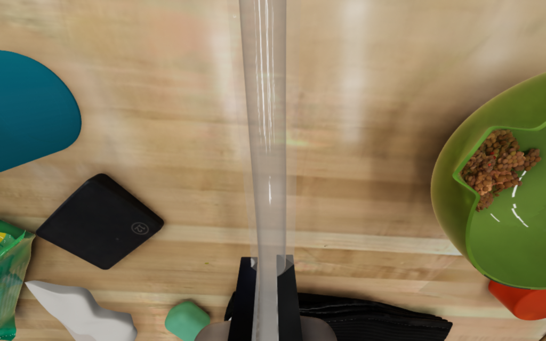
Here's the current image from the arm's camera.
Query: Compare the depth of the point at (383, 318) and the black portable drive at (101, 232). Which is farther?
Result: point at (383, 318)
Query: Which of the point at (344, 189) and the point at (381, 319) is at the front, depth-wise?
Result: point at (344, 189)
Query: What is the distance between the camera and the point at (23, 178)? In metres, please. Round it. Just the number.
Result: 0.23
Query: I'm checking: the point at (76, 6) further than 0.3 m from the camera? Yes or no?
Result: no
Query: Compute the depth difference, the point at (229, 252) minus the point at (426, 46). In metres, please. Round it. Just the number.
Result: 0.10
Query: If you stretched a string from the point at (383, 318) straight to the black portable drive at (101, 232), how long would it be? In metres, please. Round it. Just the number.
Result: 0.39
